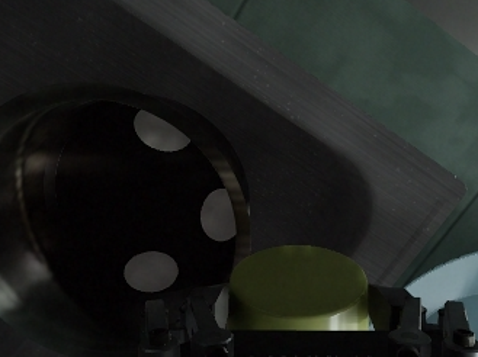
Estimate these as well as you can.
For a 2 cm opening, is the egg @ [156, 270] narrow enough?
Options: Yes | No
No
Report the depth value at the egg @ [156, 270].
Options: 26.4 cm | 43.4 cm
43.4 cm
